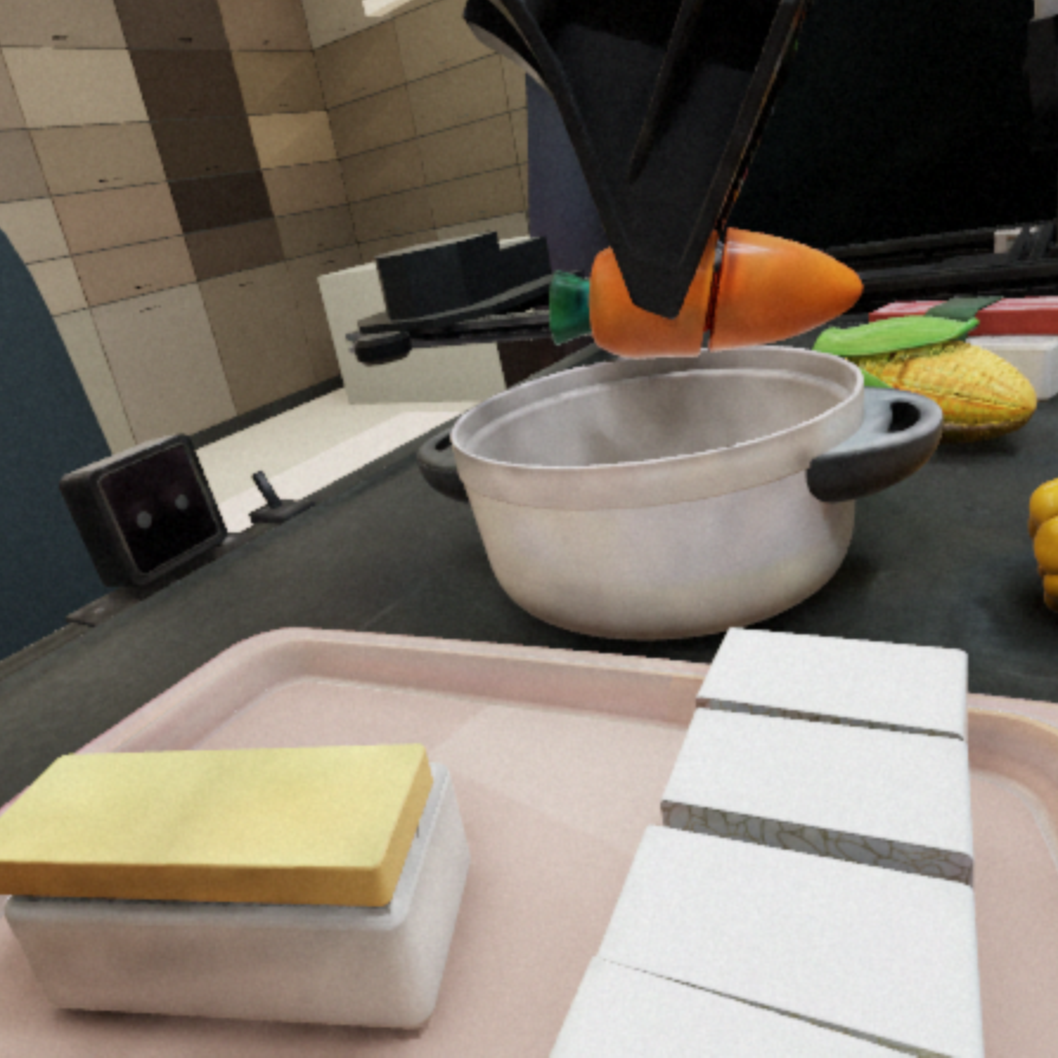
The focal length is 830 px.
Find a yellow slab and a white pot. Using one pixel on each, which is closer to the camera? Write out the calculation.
Yellow slab: at (152, 817), depth ≈ 13.7 cm
White pot: at (699, 547), depth ≈ 19.8 cm
Compare the depths: 13.7 < 19.8
Answer: yellow slab
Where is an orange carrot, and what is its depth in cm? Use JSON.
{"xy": [590, 304], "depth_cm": 23.0}
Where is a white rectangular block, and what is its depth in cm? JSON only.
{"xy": [777, 907], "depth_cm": 9.3}
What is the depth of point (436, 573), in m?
0.289
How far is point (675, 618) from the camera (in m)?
0.208
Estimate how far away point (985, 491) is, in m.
0.265
